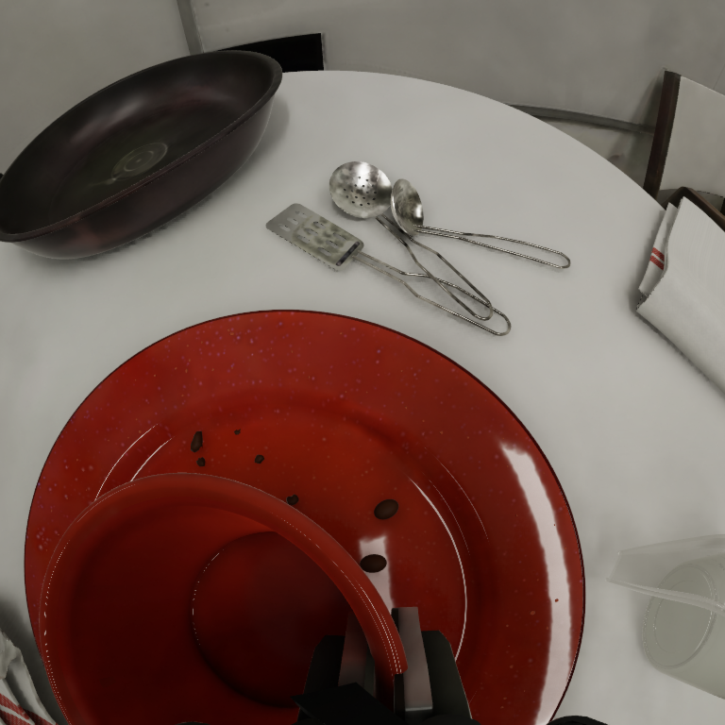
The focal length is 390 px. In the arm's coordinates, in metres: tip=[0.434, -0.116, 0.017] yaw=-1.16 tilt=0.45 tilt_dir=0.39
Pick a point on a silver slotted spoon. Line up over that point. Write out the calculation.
Silver slotted spoon: at (373, 179)
Where the gripper would land: (379, 600)
Error right in the image ~ -0.003 m
Error up in the image ~ 0.258 m
Image right, in the arm's axes = (cos(yaw), sin(yaw)) = (cos(-1.16), sin(-1.16)) = (0.399, -0.917)
Image up, in the arm's axes = (-sin(yaw), cos(yaw)) = (0.917, 0.399)
Move = error right * image right + error up * image up = -0.003 * (0.399, -0.917) + 0.258 * (0.917, 0.399) = (0.235, 0.106) m
Target = tip + move = (0.434, -0.116) + (0.235, 0.106) = (0.669, -0.010) m
Distance to move = sqrt(0.235**2 + 0.106**2) = 0.258 m
Lined up before moving (within 0.02 m)? 0.258 >= 0.02, so no
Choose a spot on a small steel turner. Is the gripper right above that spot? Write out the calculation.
Small steel turner: at (341, 257)
Where the gripper would land: (379, 600)
Error right in the image ~ -0.023 m
Error up in the image ~ 0.188 m
Image right, in the arm's axes = (cos(yaw), sin(yaw)) = (cos(-1.16), sin(-1.16)) = (0.399, -0.917)
Image up, in the arm's axes = (-sin(yaw), cos(yaw)) = (0.917, 0.399)
Move = error right * image right + error up * image up = -0.023 * (0.399, -0.917) + 0.188 * (0.917, 0.399) = (0.163, 0.096) m
Target = tip + move = (0.434, -0.116) + (0.163, 0.096) = (0.597, -0.020) m
Distance to move = sqrt(0.163**2 + 0.096**2) = 0.189 m
Lined up (within 0.02 m)? 0.189 >= 0.02, so no
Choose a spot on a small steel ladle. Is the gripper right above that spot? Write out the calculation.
Small steel ladle: at (411, 210)
Where the gripper would land: (379, 600)
Error right in the image ~ 0.022 m
Error up in the image ~ 0.228 m
Image right, in the arm's axes = (cos(yaw), sin(yaw)) = (cos(-1.16), sin(-1.16)) = (0.399, -0.917)
Image up, in the arm's axes = (-sin(yaw), cos(yaw)) = (0.917, 0.399)
Move = error right * image right + error up * image up = 0.022 * (0.399, -0.917) + 0.228 * (0.917, 0.399) = (0.218, 0.071) m
Target = tip + move = (0.434, -0.116) + (0.218, 0.071) = (0.652, -0.045) m
Distance to move = sqrt(0.218**2 + 0.071**2) = 0.229 m
Lined up (within 0.02 m)? 0.229 >= 0.02, so no
